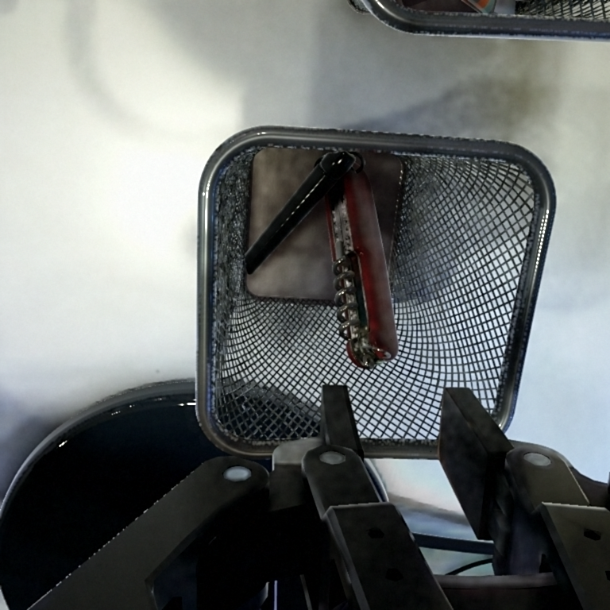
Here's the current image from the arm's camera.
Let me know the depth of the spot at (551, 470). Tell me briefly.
11.9 centimetres, roughly.

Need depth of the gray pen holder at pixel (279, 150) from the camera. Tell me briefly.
Roughly 26.4 centimetres from the viewpoint.

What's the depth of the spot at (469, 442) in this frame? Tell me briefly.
It's roughly 14.4 centimetres from the lens.

